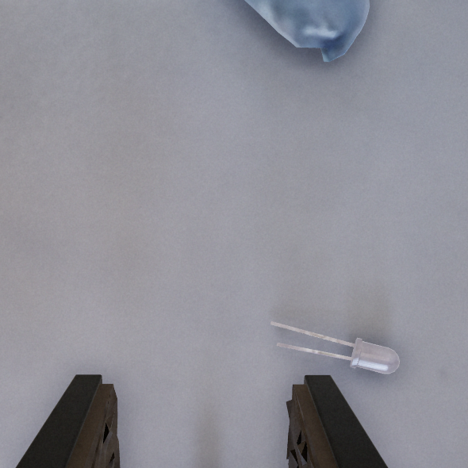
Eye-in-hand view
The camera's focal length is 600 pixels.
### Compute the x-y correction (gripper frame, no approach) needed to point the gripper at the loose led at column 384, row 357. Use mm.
right: 34, up: 8

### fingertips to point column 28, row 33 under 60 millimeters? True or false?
false

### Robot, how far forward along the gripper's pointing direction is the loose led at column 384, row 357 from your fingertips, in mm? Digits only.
20

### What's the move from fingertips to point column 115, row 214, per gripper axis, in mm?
left: 18, up: 32, forward: 37

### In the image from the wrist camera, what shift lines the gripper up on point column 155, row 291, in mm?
left: 10, up: 17

